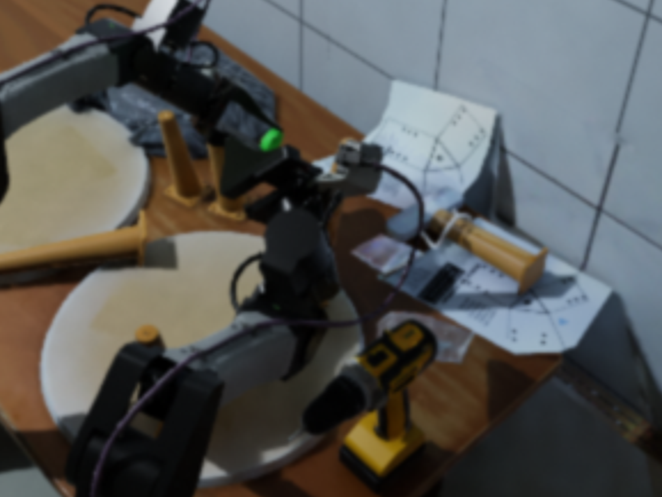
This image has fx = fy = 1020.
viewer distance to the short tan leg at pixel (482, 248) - 1.52 meters.
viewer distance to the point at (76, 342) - 1.40 meters.
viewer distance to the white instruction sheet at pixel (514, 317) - 1.47 meters.
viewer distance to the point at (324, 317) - 1.05 meters.
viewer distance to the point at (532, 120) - 1.47 meters.
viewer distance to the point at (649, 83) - 1.28 meters.
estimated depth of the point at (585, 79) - 1.36 meters.
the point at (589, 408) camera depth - 1.62 meters.
